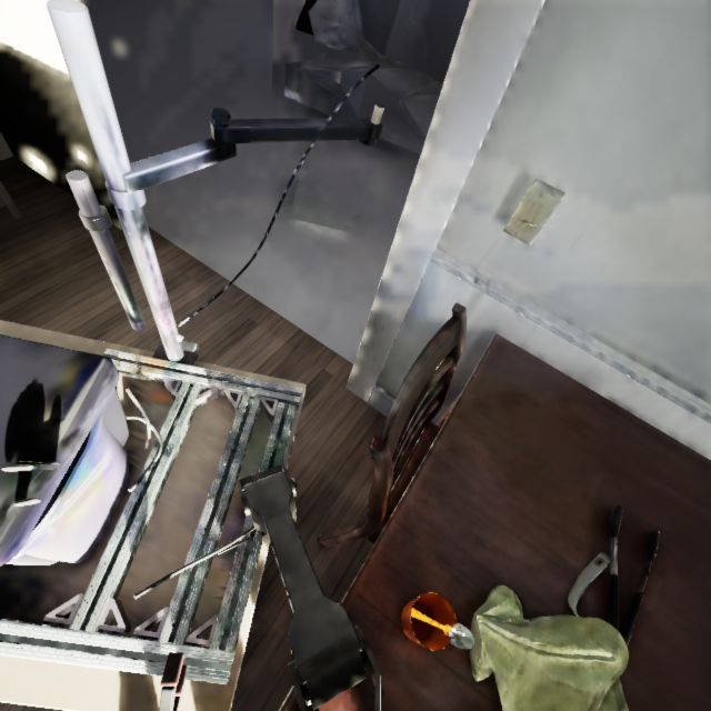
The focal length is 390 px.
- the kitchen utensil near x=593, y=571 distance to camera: 78.3 cm
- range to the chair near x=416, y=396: 79.4 cm
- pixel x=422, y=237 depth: 105.0 cm
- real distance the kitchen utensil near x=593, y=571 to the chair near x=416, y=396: 50.2 cm
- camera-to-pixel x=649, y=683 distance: 69.6 cm
